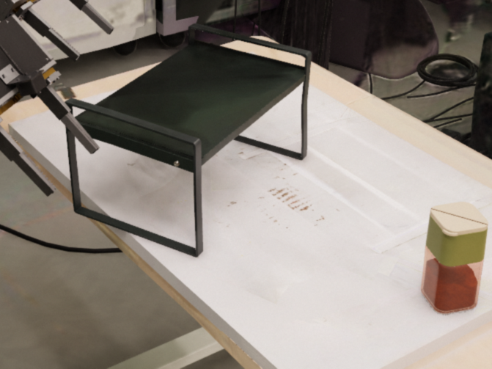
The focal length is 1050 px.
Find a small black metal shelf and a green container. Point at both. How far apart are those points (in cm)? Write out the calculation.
Small black metal shelf: at (179, 109), depth ~ 146.9 cm
Green container: at (459, 241), depth ~ 125.5 cm
Gap across the image ~ 37.6 cm
Depth gap = 146.9 - 125.5 = 21.4 cm
Distance = sqrt(gap across the image**2 + depth gap**2) = sqrt(37.6**2 + 21.4**2) = 43.3 cm
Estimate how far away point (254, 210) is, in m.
1.513
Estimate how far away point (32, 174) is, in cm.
114.3
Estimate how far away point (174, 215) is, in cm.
150.0
